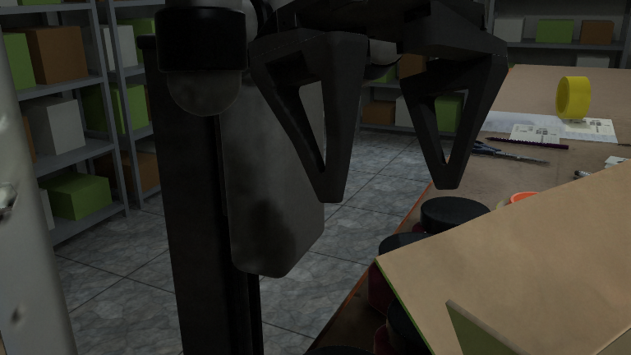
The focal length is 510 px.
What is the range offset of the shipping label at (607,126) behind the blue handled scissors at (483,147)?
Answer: around 166 mm
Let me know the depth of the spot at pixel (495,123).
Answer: around 1251 mm
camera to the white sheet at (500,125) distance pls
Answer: around 1237 mm
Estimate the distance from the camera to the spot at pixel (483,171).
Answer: around 948 mm
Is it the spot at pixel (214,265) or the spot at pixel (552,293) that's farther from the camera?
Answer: the spot at pixel (214,265)
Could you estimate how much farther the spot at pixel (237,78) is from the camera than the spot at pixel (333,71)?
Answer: around 331 mm
